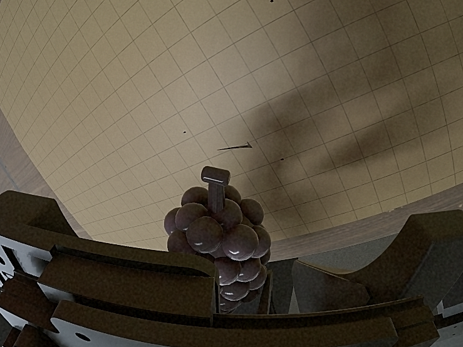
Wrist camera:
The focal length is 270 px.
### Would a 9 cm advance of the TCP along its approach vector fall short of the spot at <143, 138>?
Yes.

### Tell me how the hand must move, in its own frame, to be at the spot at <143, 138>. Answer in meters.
0.094 m left, then 0.029 m up, then 0.128 m forward.

